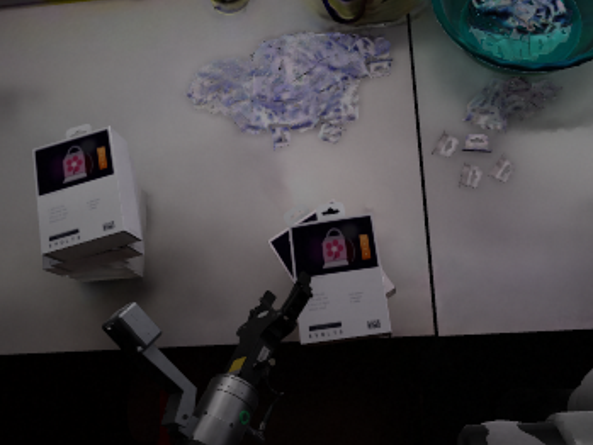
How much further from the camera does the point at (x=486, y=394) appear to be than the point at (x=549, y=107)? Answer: 337 mm
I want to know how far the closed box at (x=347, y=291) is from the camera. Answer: 659 mm
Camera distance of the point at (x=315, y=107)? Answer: 960 mm
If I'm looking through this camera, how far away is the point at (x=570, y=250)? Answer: 811 mm
